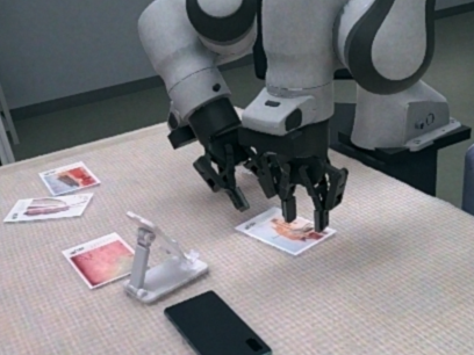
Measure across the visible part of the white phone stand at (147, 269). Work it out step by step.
Physical span ≈ 9.6 cm
Edge pixels: (131, 294), (169, 237)
Span in pixels = √((169 − 131)² + (294 − 237)²) = 69 px
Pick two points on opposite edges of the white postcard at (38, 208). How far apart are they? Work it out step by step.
Physical span ≈ 13.8 cm
Edge pixels: (10, 211), (87, 204)
Span in pixels = √((87 − 10)² + (211 − 204)²) = 77 px
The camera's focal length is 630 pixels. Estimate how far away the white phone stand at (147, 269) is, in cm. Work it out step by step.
Depth = focal length × physical span / span in pixels = 630 × 9.6 / 69 = 87.7 cm
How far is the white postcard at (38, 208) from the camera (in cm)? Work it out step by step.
Depth = focal length × physical span / span in pixels = 630 × 13.8 / 77 = 112.9 cm
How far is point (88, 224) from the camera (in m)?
1.061
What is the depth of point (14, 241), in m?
1.029
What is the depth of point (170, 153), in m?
1.314
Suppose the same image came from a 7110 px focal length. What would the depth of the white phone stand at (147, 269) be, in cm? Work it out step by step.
Depth = focal length × physical span / span in pixels = 7110 × 9.6 / 69 = 989.2 cm
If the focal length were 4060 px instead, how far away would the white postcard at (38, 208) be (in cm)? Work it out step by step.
Depth = focal length × physical span / span in pixels = 4060 × 13.8 / 77 = 727.6 cm
